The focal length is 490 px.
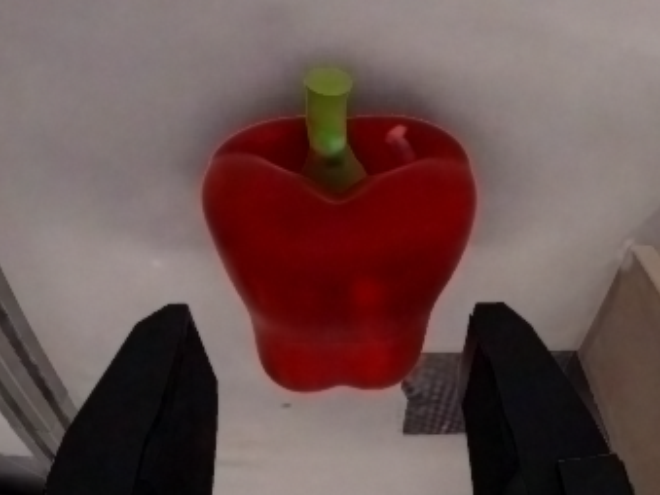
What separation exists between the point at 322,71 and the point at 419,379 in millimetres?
113

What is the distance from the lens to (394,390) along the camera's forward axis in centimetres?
16.3

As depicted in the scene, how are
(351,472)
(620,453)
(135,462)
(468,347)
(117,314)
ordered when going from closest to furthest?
1. (135,462)
2. (468,347)
3. (620,453)
4. (117,314)
5. (351,472)

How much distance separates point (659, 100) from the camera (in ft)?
0.318

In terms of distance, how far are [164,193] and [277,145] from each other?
1.59 inches

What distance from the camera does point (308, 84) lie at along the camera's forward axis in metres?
0.075

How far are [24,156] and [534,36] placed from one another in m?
0.124

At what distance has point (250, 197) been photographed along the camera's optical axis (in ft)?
0.251

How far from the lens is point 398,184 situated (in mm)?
78

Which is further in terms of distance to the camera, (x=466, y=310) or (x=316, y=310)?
(x=466, y=310)

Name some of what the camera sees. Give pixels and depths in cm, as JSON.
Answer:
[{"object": "red bell pepper", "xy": [361, 197], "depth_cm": 7.8}]

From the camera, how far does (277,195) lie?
0.076m

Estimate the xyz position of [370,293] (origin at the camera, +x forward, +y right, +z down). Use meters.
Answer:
(0.077, 0.006, 0.007)

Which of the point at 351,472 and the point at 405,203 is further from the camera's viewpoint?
the point at 351,472

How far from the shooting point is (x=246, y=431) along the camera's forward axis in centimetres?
18.1

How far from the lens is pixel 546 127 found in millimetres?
104

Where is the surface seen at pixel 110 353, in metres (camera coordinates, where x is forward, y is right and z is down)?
(0.155, -0.076, 0.035)

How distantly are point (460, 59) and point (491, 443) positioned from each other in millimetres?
75
